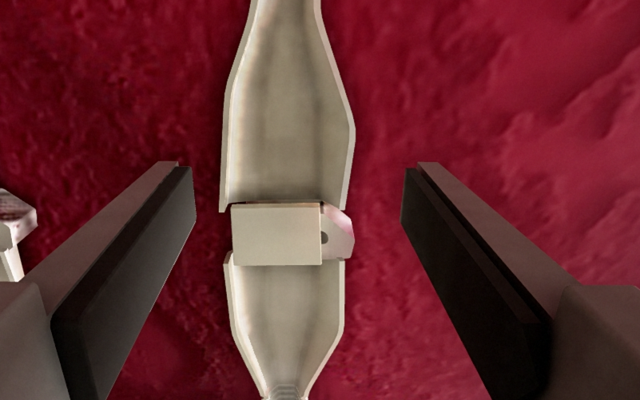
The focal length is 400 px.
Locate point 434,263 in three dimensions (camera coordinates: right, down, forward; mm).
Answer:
(18, 10, 65)

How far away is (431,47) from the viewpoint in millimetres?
95

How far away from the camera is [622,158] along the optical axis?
10.9 cm

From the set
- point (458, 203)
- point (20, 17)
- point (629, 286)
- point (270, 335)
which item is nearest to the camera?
point (629, 286)

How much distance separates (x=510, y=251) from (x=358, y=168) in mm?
59

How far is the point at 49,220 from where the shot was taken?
11.0 centimetres

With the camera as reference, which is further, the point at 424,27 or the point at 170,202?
the point at 424,27

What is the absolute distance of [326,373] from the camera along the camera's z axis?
13.8cm

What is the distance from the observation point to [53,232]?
0.111 m

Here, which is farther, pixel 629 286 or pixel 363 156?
pixel 363 156

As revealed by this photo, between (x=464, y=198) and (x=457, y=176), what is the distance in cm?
4.6

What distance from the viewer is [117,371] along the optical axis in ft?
0.154

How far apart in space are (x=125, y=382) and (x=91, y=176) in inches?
3.02

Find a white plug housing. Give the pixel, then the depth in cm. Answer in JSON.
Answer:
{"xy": [285, 301], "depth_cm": 12.0}

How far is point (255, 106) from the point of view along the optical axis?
94 millimetres

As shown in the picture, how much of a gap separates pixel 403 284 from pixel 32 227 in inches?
4.27

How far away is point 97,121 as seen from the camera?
0.098 metres

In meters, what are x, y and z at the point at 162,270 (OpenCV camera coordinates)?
(-0.025, 0.011, 0.062)
